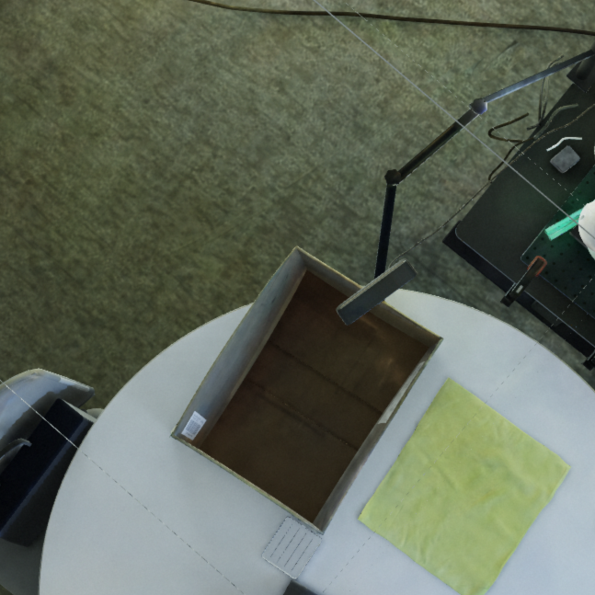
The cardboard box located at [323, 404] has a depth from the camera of 4.5 metres.
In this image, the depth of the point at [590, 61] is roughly 4.3 metres.
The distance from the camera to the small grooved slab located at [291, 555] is 4.5 metres.
